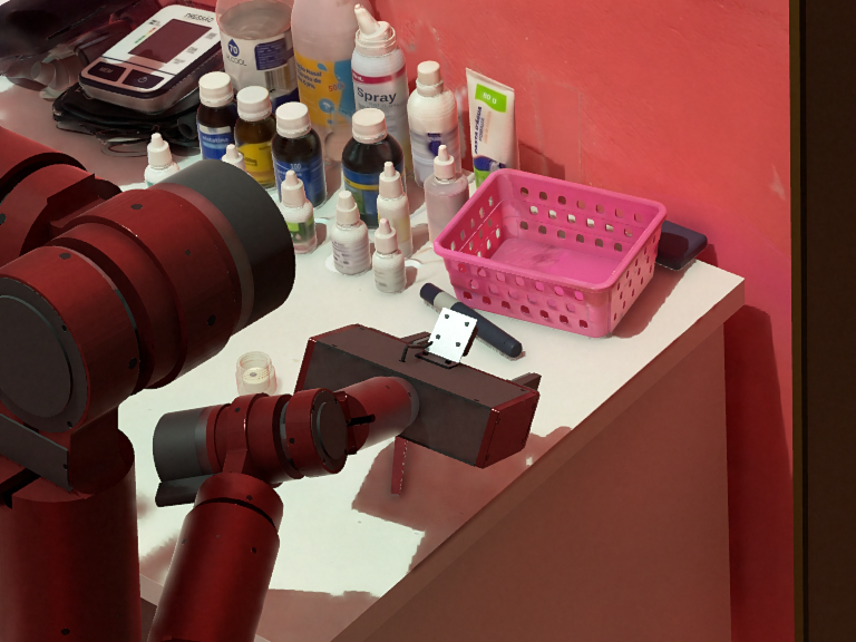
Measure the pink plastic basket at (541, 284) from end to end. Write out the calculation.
True size: about 16.9 cm
Opposite edges: (446, 226), (652, 276)
Size in pixels = sqrt((652 - 446)^2 + (276 - 226)^2) = 212 px
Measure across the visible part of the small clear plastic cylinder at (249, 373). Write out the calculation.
True size: about 3.0 cm
Opposite edges: (235, 373), (275, 373)
Size in pixels = 275 - 235 = 40 px
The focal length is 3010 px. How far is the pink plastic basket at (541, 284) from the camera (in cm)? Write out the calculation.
Depth = focal length * true size / size in pixels = 3010 * 16.9 / 212 = 239.9 cm
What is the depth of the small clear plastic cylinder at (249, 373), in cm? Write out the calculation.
Depth = focal length * true size / size in pixels = 3010 * 3.0 / 40 = 225.8 cm
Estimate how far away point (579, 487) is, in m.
2.34
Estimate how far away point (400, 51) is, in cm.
248.0
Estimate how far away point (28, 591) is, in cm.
169.4
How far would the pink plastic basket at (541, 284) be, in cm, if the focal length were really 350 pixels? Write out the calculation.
Depth = focal length * true size / size in pixels = 350 * 16.9 / 212 = 27.9 cm
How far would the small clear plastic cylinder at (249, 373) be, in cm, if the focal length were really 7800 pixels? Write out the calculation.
Depth = focal length * true size / size in pixels = 7800 * 3.0 / 40 = 585.0 cm
